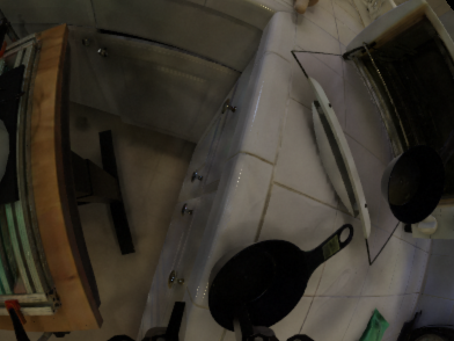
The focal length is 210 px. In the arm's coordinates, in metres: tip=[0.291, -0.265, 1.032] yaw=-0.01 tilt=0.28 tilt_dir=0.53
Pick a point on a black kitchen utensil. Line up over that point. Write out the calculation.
Black kitchen utensil: pixel (271, 291)
Going straight down, the gripper lands at: (165, 222)
Gap right in the picture ≈ 0.074 m
Gap up in the picture ≈ -0.012 m
Picture right, in the arm's axes = (cos(yaw), sin(yaw)) = (cos(-0.01), sin(-0.01)) = (1.000, -0.010)
Picture up, in the arm's axes = (-sin(yaw), cos(yaw)) = (0.010, 1.000)
Move = gap right * picture right + gap up * picture up = 0.074 * (1.000, -0.010) + (-0.012) * (0.010, 1.000) = (0.074, -0.013) m
New position = tip + move = (0.291, -0.265) + (0.074, -0.013) = (0.365, -0.278) m
Length of the move = sqrt(0.074^2 + (-0.013)^2) = 0.075 m
Lined up before moving (within 0.02 m)? 0.075 >= 0.02, so no
